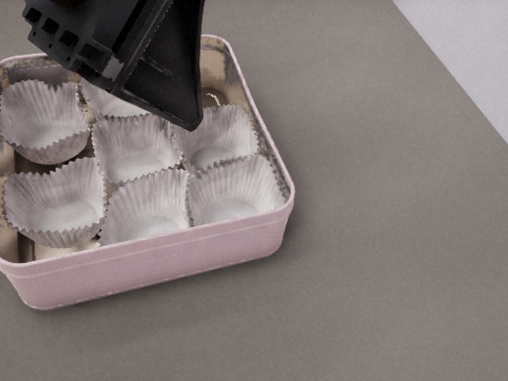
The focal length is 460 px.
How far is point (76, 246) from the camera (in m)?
0.319
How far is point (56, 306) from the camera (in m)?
0.292
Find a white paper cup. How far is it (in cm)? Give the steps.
Position in the image: (47, 194)
Endpoints: (48, 174), (65, 247)
Apparent size = sqrt((65 - 48)**2 + (247 - 174)**2) = 75 px
Actual size ~ 5.1 cm
Depth = focal length * actual size / apparent size = 460 * 5.1 / 75 = 31.3 cm
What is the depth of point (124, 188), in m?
0.315
